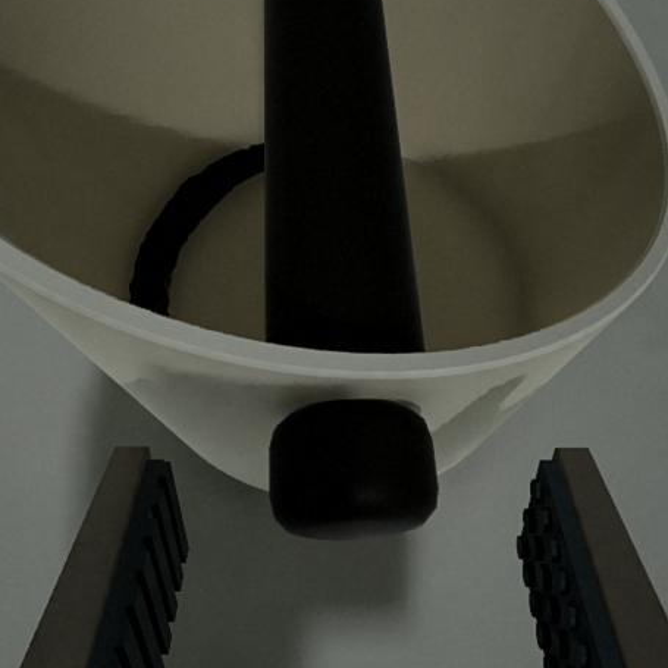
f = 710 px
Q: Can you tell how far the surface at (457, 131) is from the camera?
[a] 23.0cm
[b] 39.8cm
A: [a] 23.0cm
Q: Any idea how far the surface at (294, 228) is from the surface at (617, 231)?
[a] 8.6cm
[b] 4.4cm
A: [a] 8.6cm
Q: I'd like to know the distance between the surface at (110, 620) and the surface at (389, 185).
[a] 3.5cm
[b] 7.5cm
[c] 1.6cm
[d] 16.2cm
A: [b] 7.5cm
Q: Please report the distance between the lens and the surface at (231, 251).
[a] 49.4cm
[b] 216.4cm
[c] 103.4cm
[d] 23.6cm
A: [d] 23.6cm
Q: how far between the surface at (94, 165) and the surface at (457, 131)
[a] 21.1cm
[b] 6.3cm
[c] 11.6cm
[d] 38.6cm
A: [c] 11.6cm
